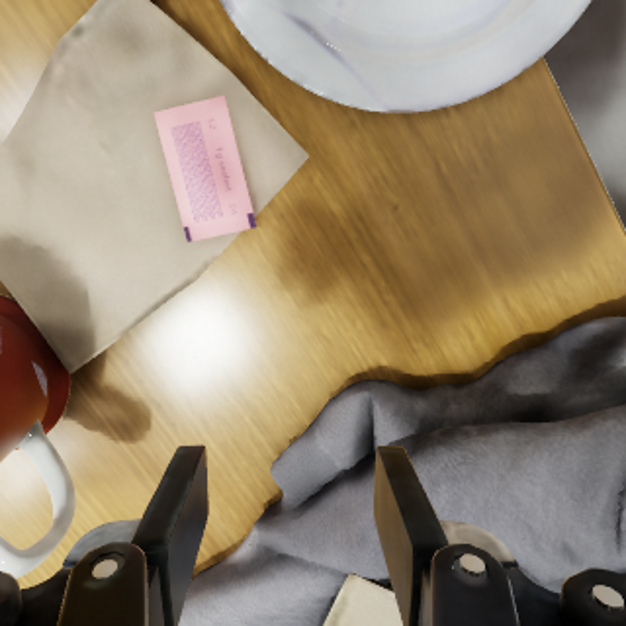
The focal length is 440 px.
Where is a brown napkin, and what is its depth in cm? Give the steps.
Pixel: (98, 159)
Endpoints: (3, 283), (222, 64)
Apparent span = √((222 - 3)² + (283 - 64)²) = 310 px
Real span ≈ 15.2 cm
Depth = focal length × real span / apparent span = 440 × 15.2 / 310 = 21.6 cm
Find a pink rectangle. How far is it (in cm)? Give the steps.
Pixel: (194, 126)
Endpoints: (189, 104), (221, 234)
Apparent span = √((221 - 189)² + (234 - 104)²) = 134 px
Real span ≈ 6.0 cm
Depth = focal length × real span / apparent span = 440 × 6.0 / 134 = 19.7 cm
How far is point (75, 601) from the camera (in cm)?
6.5
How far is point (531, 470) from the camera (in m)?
0.172
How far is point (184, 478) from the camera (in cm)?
9.9
